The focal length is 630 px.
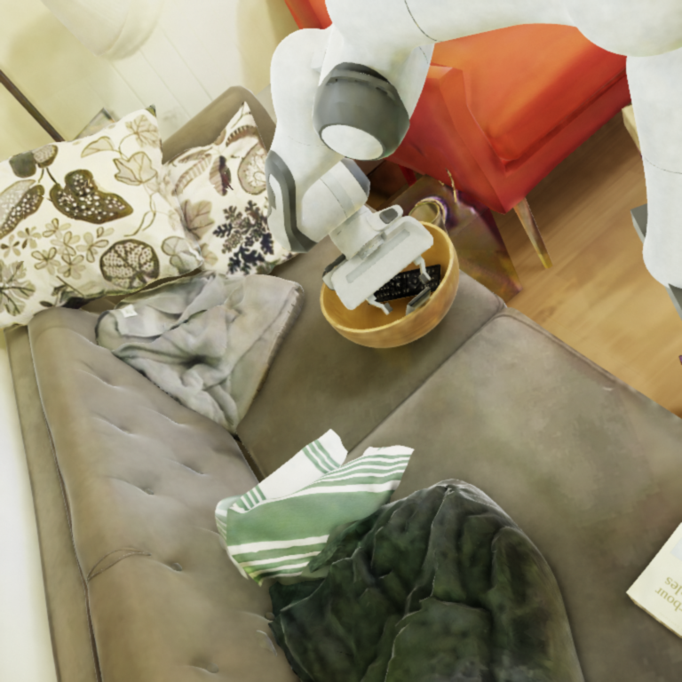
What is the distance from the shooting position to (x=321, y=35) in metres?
0.71

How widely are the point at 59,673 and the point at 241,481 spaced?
0.44 metres

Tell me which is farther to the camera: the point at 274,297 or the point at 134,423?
the point at 274,297

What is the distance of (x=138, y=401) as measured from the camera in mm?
1212

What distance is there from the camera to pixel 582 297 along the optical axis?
5.374 ft

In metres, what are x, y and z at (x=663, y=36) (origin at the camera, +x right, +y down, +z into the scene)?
(0.190, -0.179, 0.372)

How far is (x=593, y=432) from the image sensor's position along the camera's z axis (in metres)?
0.93

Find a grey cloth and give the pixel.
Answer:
(173, 324)

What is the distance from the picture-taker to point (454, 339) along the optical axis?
1.19m

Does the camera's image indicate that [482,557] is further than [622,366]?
No

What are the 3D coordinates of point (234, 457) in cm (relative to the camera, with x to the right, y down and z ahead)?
(-20.7, 22.8, 123.3)

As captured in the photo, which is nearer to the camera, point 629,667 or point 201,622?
point 629,667

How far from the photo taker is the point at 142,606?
0.78 m

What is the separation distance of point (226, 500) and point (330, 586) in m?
0.20

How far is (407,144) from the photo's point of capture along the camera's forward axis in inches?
65.65

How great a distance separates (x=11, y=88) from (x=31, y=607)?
1220 mm

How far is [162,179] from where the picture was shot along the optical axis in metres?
1.47

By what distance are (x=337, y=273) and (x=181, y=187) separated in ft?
1.90
